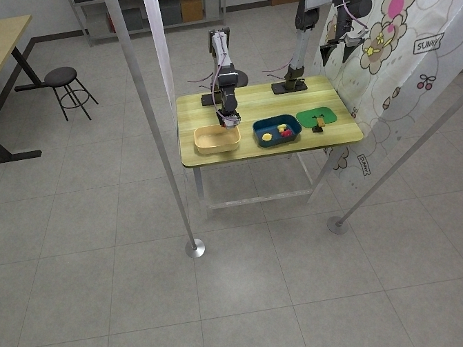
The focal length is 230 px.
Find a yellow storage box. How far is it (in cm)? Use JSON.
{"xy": [206, 141], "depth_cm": 128.6}
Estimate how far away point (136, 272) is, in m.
1.677
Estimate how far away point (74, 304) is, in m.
1.594
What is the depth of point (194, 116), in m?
1.403
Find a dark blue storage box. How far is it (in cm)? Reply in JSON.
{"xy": [268, 123], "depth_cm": 128.2}
